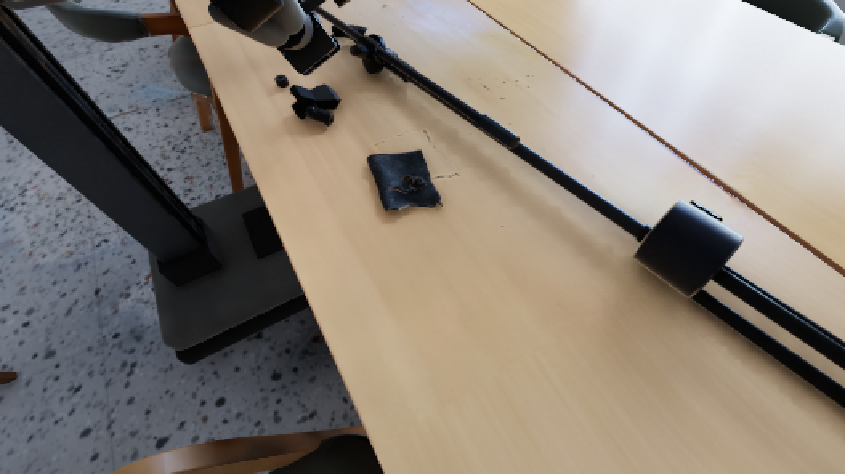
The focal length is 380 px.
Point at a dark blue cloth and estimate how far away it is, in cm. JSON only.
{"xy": [396, 167], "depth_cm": 58.3}
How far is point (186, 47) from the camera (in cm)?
137.6
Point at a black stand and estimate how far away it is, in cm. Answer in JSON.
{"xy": [672, 244], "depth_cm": 42.0}
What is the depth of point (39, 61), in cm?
63.9
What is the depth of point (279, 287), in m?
1.094
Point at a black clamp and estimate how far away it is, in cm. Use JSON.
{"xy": [316, 103], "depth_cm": 66.3}
